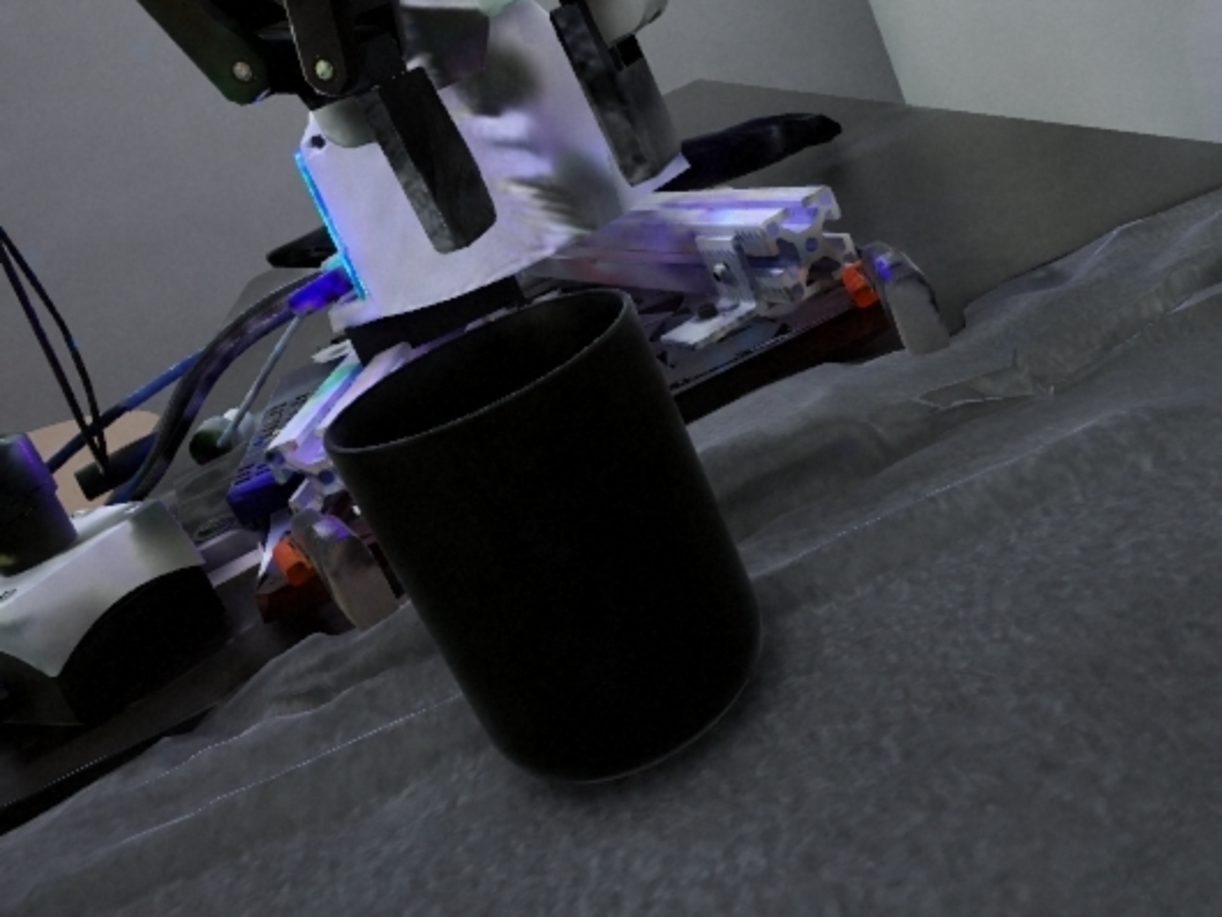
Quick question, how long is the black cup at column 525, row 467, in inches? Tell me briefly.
In real life, the black cup at column 525, row 467 is about 5.0 in long.

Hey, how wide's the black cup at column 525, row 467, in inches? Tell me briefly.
Width-wise, the black cup at column 525, row 467 comes in at 3.0 in.

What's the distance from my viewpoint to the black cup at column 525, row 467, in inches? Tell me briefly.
The camera sees the black cup at column 525, row 467 at a depth of 11.5 in.

